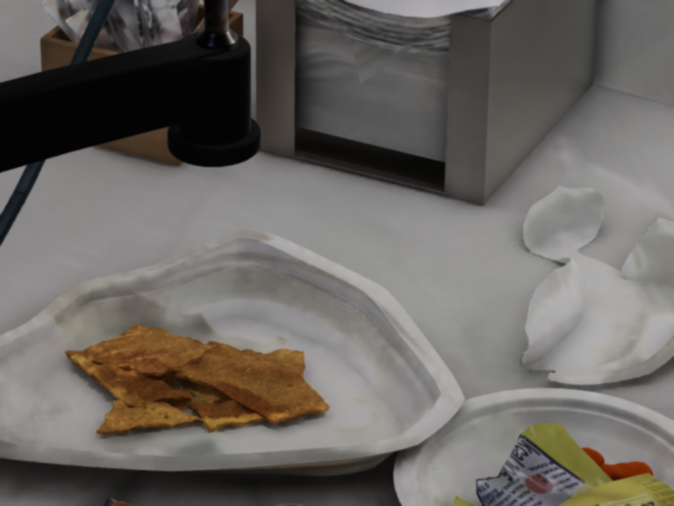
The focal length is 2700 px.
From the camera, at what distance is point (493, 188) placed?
4.817 ft

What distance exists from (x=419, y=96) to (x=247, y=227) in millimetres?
117

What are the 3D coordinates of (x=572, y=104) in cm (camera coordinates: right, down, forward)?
(13.6, -8.6, 156.1)

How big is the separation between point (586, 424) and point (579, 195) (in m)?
0.207

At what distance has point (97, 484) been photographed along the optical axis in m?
1.234

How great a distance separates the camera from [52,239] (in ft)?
4.678

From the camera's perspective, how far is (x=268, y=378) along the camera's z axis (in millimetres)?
1294

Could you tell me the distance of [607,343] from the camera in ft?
4.400

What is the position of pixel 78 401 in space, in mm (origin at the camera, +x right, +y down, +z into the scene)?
(-124, 71, 1290)

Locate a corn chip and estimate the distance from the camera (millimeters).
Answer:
(282, 386), 1291 millimeters

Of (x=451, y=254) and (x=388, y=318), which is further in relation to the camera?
(x=451, y=254)

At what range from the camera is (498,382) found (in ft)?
4.304

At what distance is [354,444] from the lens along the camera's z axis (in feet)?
4.137

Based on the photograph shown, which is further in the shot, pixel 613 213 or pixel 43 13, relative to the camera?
pixel 43 13

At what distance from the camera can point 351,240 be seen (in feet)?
4.688

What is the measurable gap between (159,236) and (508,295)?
0.626 ft

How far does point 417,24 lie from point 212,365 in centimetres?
23.8

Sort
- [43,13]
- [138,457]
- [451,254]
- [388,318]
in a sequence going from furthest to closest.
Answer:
[43,13], [451,254], [388,318], [138,457]
